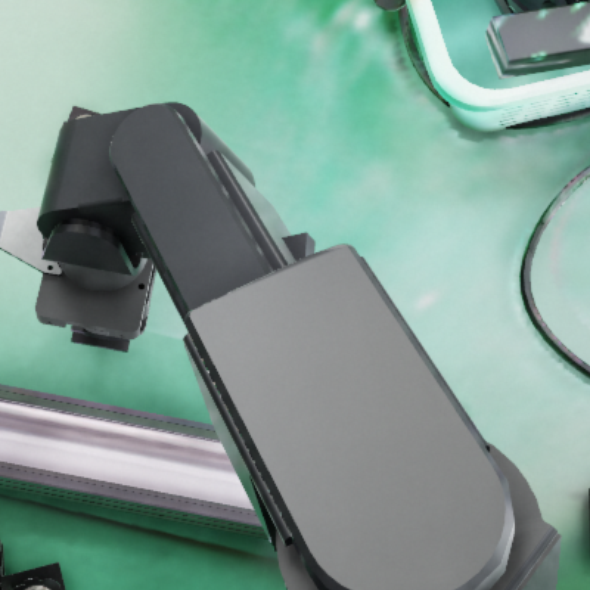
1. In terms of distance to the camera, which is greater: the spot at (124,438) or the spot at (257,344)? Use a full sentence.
Out of the spot at (124,438) and the spot at (257,344), the one further from the camera is the spot at (124,438).
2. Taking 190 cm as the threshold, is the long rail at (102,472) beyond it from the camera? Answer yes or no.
no
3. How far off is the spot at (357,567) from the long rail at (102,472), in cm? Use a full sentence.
A straight line from the long rail at (102,472) to the spot at (357,567) would be 42.7 cm long.
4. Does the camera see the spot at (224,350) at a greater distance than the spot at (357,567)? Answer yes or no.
yes
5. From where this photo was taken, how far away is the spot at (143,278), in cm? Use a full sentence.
From the lens, the spot at (143,278) is about 74.1 cm away.
